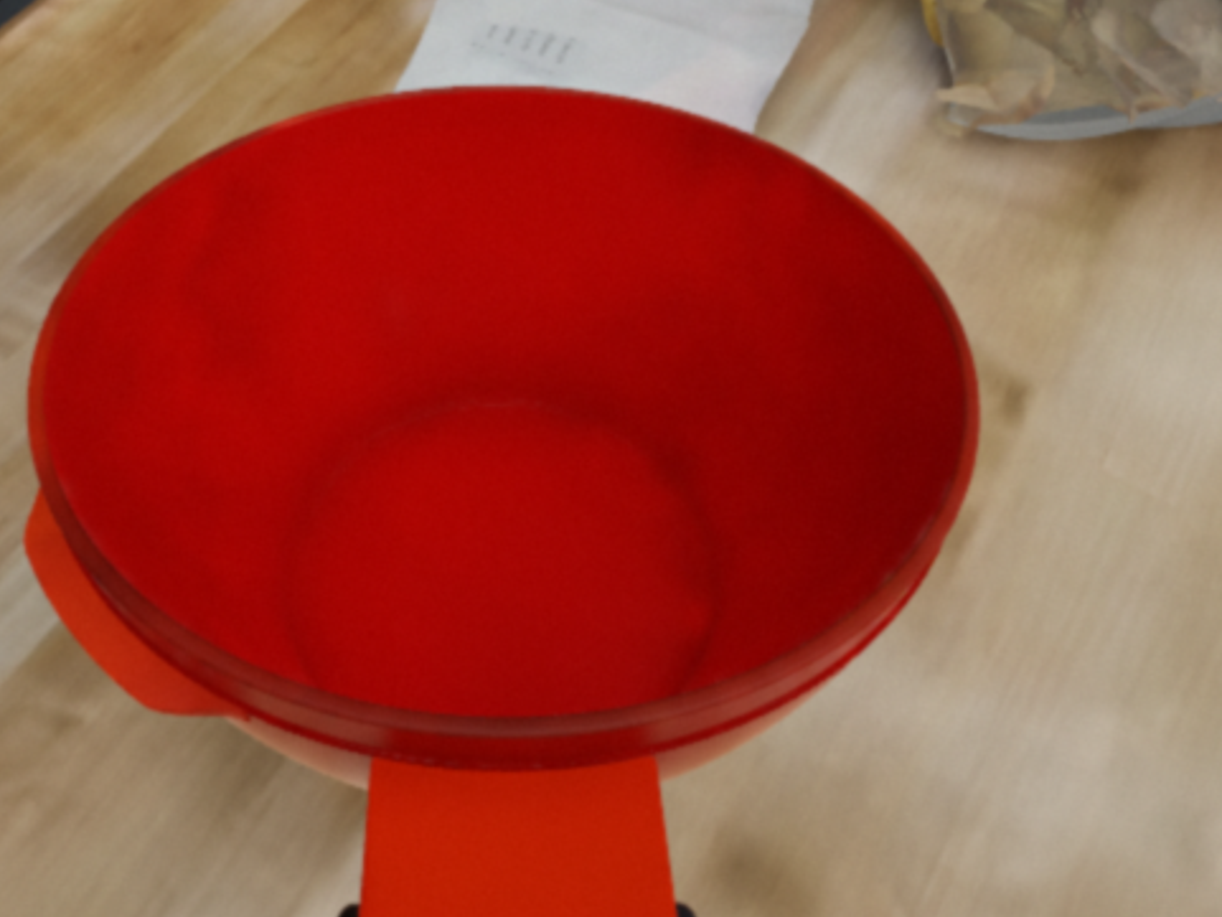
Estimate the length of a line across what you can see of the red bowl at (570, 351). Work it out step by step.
Actual span: about 10.5 cm
Opposite edges: (28, 379), (777, 721)
Span in pixels = sqrt((777 - 28)^2 + (721 - 379)^2) = 823 px
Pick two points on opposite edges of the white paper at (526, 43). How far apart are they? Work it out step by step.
Actual span: about 4.4 cm
Opposite edges: (478, 27), (578, 61)
Span in pixels = sqrt((578 - 478)^2 + (61 - 27)^2) = 106 px
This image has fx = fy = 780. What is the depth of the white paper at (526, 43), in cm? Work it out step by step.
Depth = focal length * actual span / span in pixels = 780 * 4.4 / 106 = 32.4 cm
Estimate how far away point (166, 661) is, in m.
0.087
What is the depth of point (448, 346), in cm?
20.0
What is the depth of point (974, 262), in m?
0.274
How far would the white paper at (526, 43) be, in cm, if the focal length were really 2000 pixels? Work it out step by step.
Depth = focal length * actual span / span in pixels = 2000 * 4.4 / 106 = 83.0 cm
